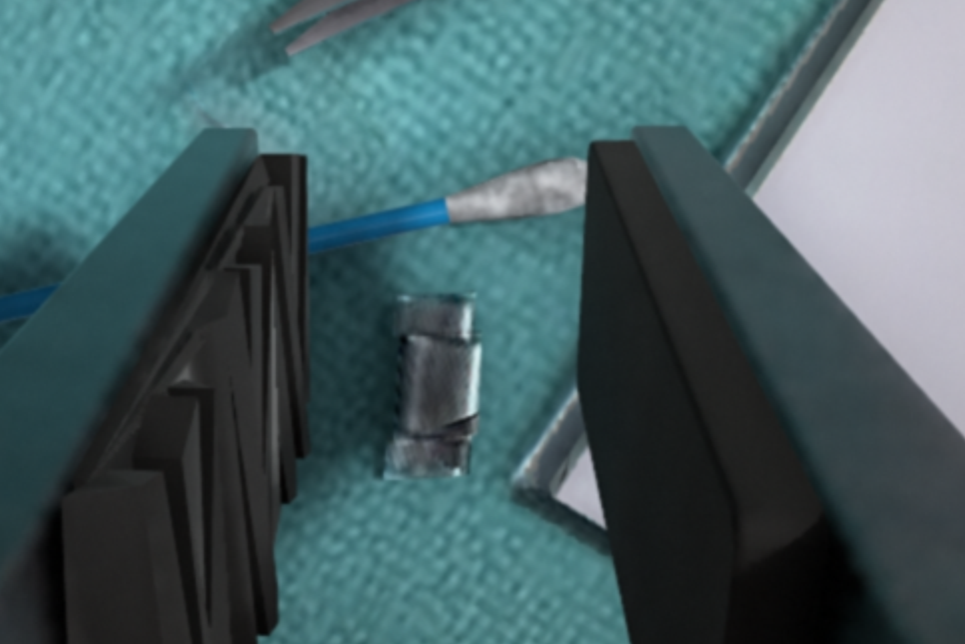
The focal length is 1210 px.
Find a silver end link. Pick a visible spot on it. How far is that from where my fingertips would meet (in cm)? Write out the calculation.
Where the fingertips would meet: at (443, 267), depth ≈ 8.6 cm
Silver end link: at (434, 319), depth ≈ 11.6 cm
Forward = object depth - fingertip depth = 11.6 - 8.6 = 3.0 cm
Right of the fingertips ≈ 0.0 cm
Down from the fingertips ≈ 0.3 cm
Distance = sqrt(forward^2 + right^2 + down^2) = sqrt(3.0^2 + 0.0^2 + 0.3^2) = 3.0 cm
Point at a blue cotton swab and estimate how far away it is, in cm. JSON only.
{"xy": [560, 181], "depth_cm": 11.2}
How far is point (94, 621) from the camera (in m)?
0.042
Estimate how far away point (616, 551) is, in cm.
6.8
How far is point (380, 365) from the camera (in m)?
0.120
